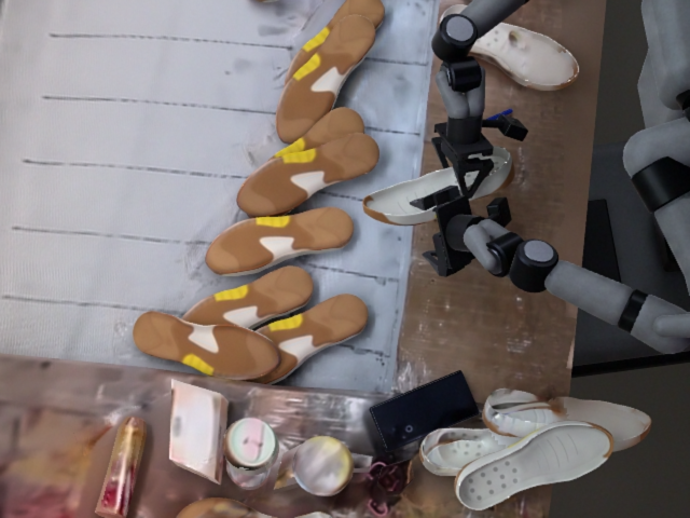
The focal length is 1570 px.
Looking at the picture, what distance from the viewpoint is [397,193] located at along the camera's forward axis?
2.659 meters

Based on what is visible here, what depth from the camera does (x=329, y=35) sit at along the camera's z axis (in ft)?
9.358

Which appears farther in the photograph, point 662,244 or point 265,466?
point 662,244

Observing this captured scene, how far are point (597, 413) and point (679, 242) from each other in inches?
16.97

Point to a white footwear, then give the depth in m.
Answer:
(526, 59), 2.817 m

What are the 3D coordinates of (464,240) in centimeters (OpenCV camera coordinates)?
(18.3, -2.9, 242.1)

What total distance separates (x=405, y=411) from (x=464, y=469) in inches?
5.75

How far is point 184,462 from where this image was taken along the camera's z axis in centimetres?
256.3

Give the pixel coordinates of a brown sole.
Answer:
[258, 191]

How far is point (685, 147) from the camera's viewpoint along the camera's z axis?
2269 mm

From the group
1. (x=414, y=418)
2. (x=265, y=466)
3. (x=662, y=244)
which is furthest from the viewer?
(x=662, y=244)

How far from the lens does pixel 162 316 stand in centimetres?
273.1

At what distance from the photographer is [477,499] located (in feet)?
8.389

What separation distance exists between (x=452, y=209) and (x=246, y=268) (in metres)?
0.463

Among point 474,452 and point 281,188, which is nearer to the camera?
point 474,452

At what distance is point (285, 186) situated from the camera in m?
2.783

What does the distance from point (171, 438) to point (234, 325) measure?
0.775ft

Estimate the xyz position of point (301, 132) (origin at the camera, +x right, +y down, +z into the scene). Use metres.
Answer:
(-0.079, -0.228, 2.839)

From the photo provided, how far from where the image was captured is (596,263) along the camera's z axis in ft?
10.795
